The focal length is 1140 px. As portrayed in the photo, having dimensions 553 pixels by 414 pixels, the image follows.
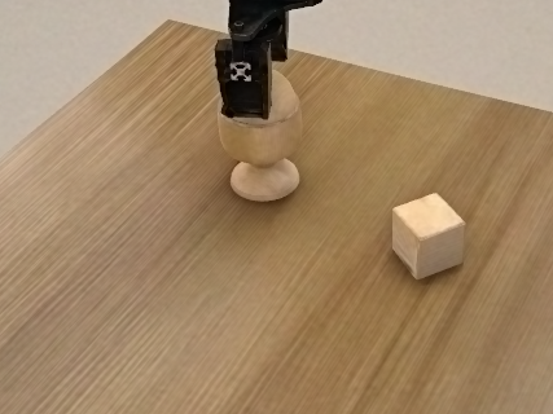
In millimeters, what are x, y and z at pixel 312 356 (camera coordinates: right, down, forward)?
(18, 76, 579)

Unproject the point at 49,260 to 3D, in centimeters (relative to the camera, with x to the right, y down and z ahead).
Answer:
(-12.7, 3.0, 64.7)

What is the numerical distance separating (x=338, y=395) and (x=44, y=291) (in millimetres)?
177

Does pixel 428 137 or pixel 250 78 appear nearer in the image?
pixel 250 78

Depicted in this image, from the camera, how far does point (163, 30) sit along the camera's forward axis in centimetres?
84.0

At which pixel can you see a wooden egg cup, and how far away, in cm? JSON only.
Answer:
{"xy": [251, 177], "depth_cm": 67.9}

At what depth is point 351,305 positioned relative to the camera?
0.606 m

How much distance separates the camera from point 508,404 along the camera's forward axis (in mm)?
547

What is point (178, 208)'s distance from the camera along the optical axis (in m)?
0.677

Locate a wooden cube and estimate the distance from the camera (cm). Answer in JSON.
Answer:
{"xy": [435, 245], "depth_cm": 60.8}

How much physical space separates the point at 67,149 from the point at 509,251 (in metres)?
0.286

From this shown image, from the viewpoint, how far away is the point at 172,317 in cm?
60.7

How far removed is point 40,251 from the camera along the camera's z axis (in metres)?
0.654

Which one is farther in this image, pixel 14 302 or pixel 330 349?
pixel 14 302

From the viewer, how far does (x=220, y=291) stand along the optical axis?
62.0cm

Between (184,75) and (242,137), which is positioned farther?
(184,75)

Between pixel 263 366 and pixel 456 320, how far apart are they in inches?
4.08

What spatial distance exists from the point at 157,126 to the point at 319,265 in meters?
0.174

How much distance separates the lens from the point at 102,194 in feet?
2.269
